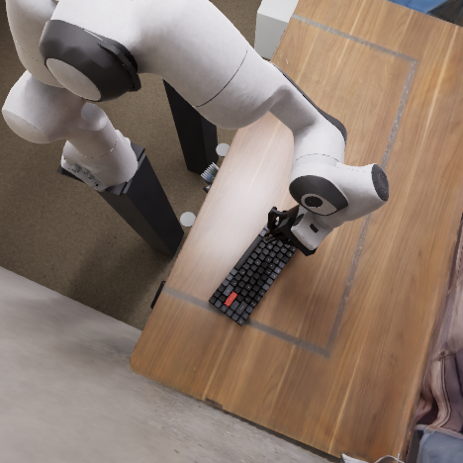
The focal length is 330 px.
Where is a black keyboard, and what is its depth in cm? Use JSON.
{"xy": [243, 285], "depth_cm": 91.3}
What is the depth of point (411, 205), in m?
1.017
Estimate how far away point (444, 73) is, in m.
1.146
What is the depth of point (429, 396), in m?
0.843
